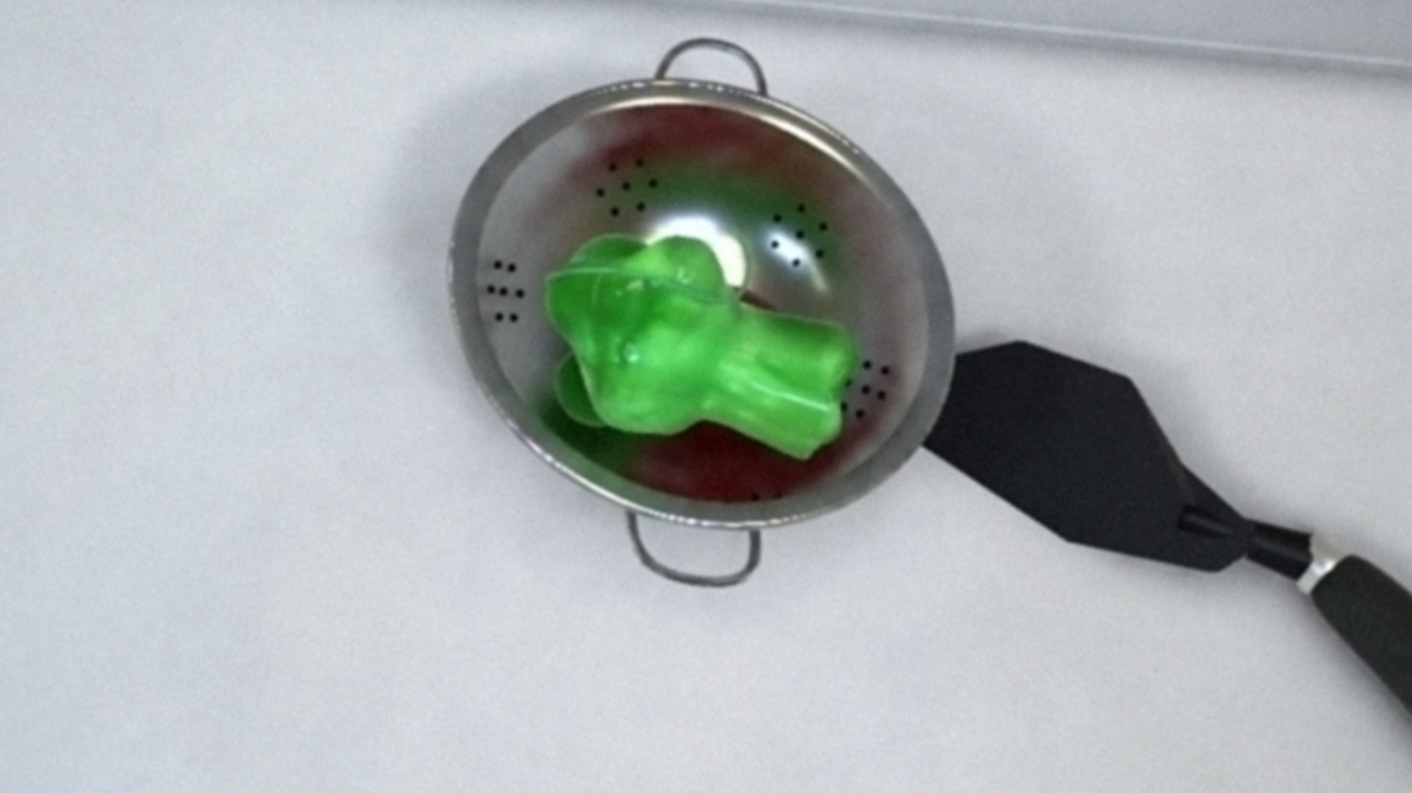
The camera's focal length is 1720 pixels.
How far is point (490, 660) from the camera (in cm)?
36.2
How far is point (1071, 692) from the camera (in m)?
0.365
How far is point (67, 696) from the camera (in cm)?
35.3
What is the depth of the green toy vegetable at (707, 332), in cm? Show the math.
True size ≈ 6.0 cm
Edges: (547, 307), (859, 356)
Size in pixels = √((859 − 547)² + (356 − 307)²) = 316 px
Distance from the camera = focal length × true size ÷ size in pixels = 1720 × 6.0 ÷ 316 = 32.7 cm
